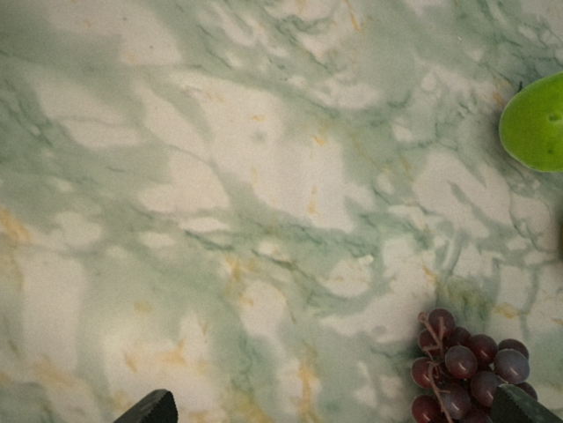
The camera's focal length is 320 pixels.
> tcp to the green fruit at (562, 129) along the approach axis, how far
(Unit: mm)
125mm.
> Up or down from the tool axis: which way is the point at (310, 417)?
Down.
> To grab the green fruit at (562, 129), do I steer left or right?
Right.
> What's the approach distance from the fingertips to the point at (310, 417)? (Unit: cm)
7.4cm.
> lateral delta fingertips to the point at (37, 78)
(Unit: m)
Left: 0.145m.
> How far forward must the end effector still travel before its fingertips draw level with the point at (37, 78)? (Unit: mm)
105mm.
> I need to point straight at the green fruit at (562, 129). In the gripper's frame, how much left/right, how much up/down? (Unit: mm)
Right: 135mm / up: 60mm.
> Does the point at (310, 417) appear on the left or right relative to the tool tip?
Left.
